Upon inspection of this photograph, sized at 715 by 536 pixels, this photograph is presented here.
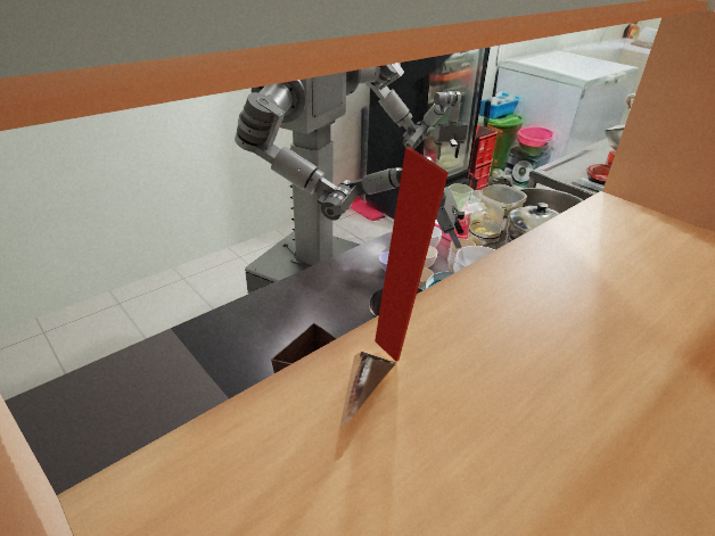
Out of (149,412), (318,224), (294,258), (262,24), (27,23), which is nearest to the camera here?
(27,23)

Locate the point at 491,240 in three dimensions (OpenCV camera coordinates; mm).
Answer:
(510, -105, 1879)

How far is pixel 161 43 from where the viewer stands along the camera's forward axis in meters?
0.560

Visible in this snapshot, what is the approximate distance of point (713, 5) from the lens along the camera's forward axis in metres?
1.622

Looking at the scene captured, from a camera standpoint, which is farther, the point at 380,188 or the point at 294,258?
the point at 294,258

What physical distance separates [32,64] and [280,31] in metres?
0.293

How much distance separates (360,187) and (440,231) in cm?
39.6

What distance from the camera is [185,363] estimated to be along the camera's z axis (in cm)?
142.9

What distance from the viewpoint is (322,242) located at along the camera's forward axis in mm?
2493

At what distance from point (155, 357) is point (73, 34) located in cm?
110.7

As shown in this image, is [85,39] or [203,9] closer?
[85,39]

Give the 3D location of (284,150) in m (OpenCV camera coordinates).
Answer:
(-0.258, -0.414, 1.746)

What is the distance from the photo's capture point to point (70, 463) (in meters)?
1.156

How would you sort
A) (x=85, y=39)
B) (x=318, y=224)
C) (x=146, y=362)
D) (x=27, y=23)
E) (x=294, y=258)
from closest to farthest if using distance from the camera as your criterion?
(x=27, y=23), (x=85, y=39), (x=146, y=362), (x=318, y=224), (x=294, y=258)

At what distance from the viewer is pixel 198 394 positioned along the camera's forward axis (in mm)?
1337

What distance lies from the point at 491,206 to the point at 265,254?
1.242 meters

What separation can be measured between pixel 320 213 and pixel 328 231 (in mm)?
156

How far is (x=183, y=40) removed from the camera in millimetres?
574

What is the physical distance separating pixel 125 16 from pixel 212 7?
0.330ft

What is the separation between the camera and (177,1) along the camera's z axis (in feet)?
1.809

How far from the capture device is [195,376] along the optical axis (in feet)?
4.562

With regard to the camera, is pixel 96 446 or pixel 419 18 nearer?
pixel 419 18

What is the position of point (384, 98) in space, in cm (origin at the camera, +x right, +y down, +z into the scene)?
(13.8, -86.8, 252.7)
